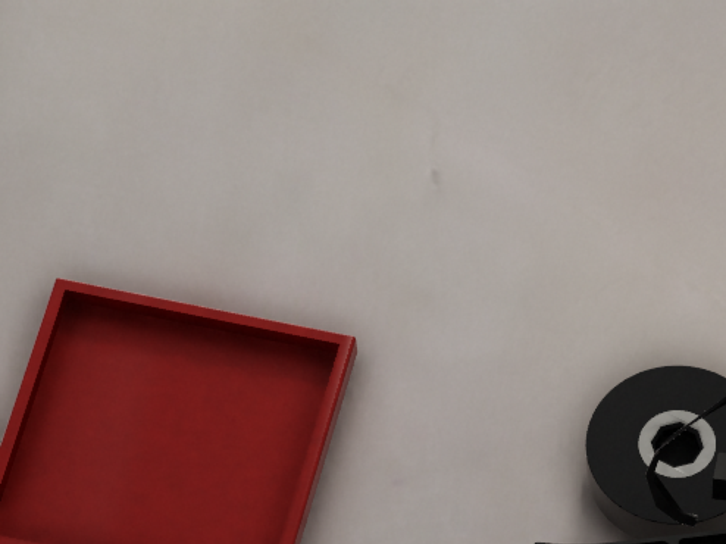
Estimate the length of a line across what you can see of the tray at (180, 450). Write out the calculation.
Real size ≈ 9.1 cm
Edge pixels: (10, 415), (320, 477)
Apparent size = sqrt((320 - 10)^2 + (477 - 415)^2) = 316 px
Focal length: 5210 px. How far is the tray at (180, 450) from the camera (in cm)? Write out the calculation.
Depth = focal length * real size / apparent size = 5210 * 9.1 / 316 = 150.0 cm
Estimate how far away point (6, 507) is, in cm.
148.0
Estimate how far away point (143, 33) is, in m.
1.56
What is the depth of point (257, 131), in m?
1.54
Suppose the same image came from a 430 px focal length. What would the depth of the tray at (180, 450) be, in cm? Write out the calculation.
Depth = focal length * real size / apparent size = 430 * 9.1 / 316 = 12.4 cm
